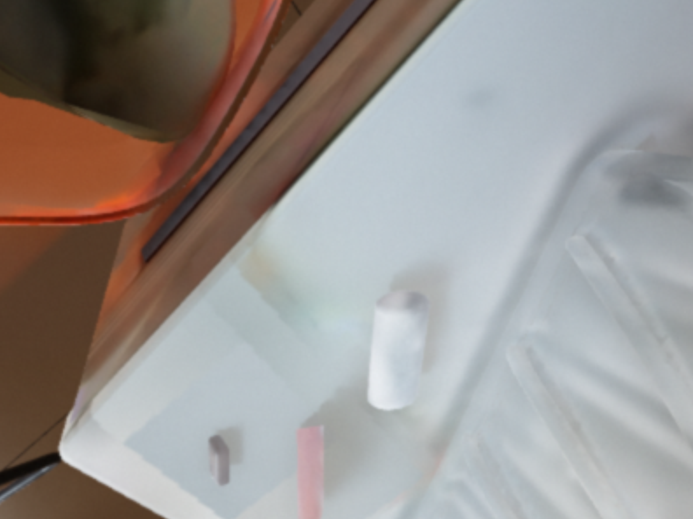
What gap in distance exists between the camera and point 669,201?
0.598 ft

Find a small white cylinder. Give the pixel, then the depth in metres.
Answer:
(392, 378), 0.185 metres

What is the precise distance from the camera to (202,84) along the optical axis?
0.364m

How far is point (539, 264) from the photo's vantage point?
0.678 ft

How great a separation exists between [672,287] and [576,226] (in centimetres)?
3.8

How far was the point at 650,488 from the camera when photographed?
0.154 m

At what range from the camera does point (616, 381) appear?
0.567 feet

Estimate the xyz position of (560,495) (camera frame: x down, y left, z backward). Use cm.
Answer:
(8.5, -7.1, -17.5)

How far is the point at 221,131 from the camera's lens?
0.313 m

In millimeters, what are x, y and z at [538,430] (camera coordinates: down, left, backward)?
(67, -68, -191)

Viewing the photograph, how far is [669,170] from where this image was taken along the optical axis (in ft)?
0.663

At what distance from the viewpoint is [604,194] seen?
0.644ft

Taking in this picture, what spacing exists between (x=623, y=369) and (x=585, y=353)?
0.047 feet

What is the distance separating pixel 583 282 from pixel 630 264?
0.054ft
